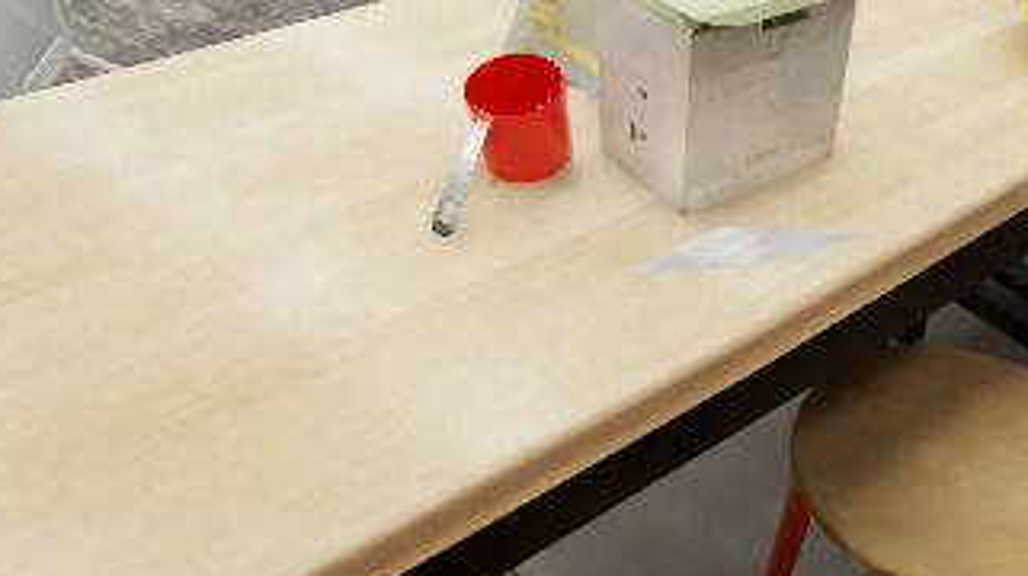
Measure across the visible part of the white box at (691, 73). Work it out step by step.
Actual size: about 18.8 cm
Opposite edges: (599, 77), (845, 69)
Size in the image = sqrt((845 - 599)^2 + (77 - 69)^2) = 246 px
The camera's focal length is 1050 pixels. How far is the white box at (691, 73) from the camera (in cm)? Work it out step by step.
Depth = focal length * actual size / size in the image = 1050 * 18.8 / 246 = 80.2 cm
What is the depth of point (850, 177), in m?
0.842
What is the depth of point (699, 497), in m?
1.826
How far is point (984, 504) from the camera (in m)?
1.005
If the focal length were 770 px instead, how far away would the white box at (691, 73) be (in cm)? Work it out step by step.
Depth = focal length * actual size / size in the image = 770 * 18.8 / 246 = 58.8 cm
